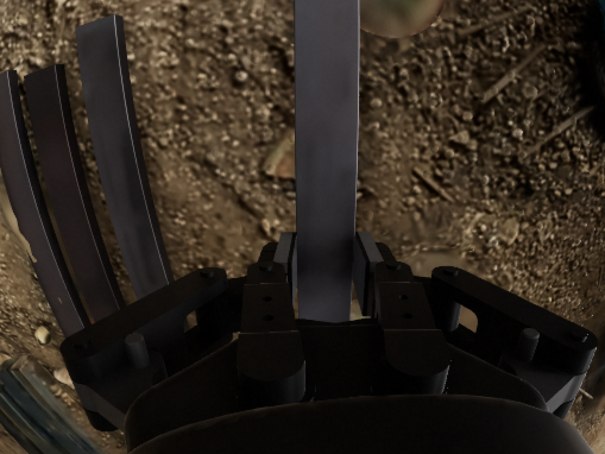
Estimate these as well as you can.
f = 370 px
The distance from the camera to the spot at pixel [396, 449] is 0.9 inches.
distance from the spot at pixel [398, 325] to the grey purple metal bar at [332, 254] is roughly 3.2 inches
The depth of the spot at pixel [297, 338] is 2.7 inches.
The vector from the spot at pixel [290, 277] to the spot at pixel [304, 238] has a length of 1.2 inches.
